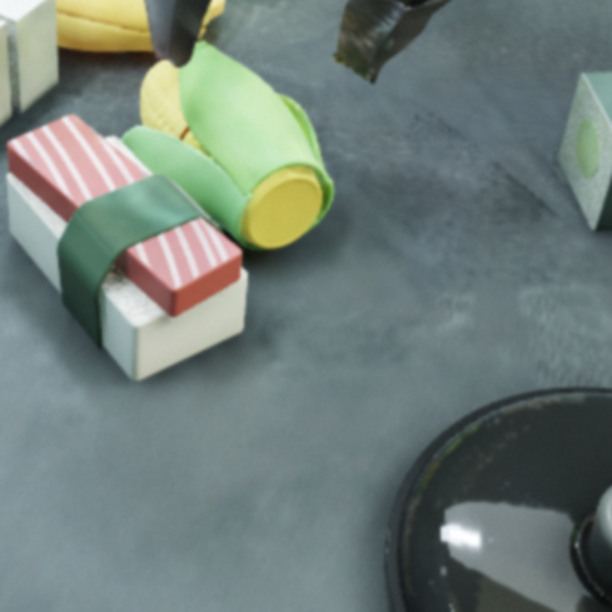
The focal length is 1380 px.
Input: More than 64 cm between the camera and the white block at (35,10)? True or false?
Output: false
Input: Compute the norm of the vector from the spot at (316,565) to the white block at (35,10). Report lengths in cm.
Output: 19.9
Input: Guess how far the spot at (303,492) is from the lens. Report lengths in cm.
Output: 35.1
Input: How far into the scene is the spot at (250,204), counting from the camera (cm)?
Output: 38.5
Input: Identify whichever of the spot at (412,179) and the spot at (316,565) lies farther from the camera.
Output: spot at (412,179)
